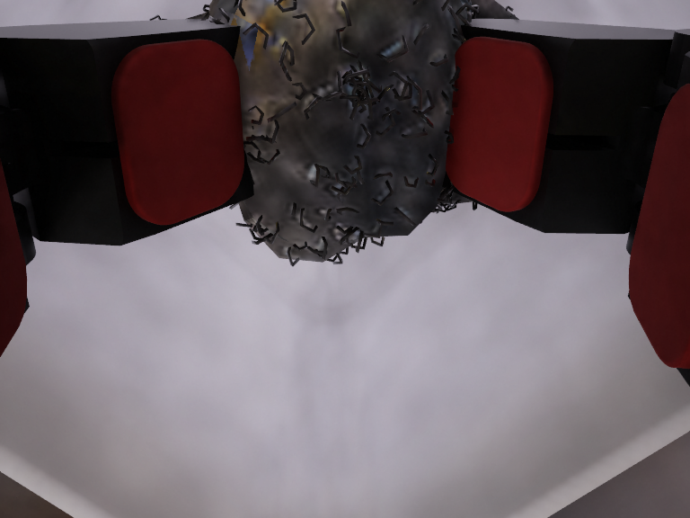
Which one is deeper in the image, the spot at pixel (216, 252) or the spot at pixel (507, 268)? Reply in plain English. the spot at pixel (216, 252)
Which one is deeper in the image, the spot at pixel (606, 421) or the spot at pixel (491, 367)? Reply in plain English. the spot at pixel (491, 367)
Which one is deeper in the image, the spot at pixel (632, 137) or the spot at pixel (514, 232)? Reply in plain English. the spot at pixel (514, 232)
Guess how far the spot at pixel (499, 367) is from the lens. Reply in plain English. Close to 0.152 m.
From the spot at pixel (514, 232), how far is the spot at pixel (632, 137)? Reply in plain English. approx 0.071 m
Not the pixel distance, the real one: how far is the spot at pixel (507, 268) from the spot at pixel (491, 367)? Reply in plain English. Just about 0.034 m.
